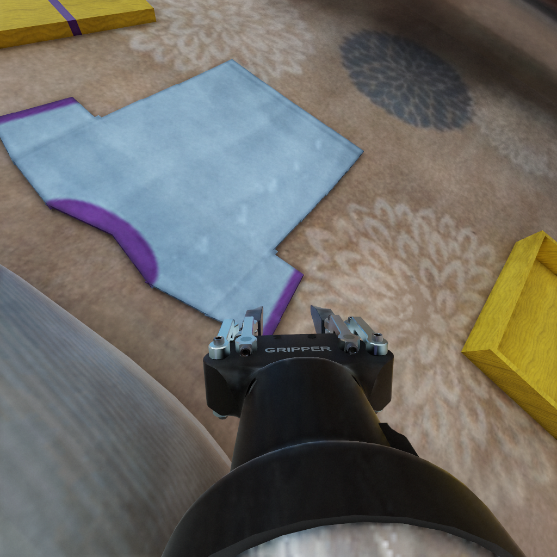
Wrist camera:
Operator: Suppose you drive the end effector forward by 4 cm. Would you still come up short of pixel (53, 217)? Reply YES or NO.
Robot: YES
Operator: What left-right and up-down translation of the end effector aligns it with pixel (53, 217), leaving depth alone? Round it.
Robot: Needs 29 cm left and 9 cm up to point at pixel (53, 217).
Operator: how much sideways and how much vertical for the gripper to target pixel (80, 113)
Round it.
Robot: Jog 30 cm left and 25 cm up.
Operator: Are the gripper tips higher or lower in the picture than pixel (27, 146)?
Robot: The gripper tips are lower in the picture.
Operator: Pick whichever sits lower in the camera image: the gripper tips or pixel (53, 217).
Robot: In the camera image, the gripper tips appear lower than pixel (53, 217).
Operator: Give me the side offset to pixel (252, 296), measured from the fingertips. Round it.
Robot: It comes to 4 cm left.
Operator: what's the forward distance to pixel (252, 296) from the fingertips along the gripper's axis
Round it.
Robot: 8 cm from the fingertips.
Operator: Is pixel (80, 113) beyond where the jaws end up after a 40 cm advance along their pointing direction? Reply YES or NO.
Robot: NO
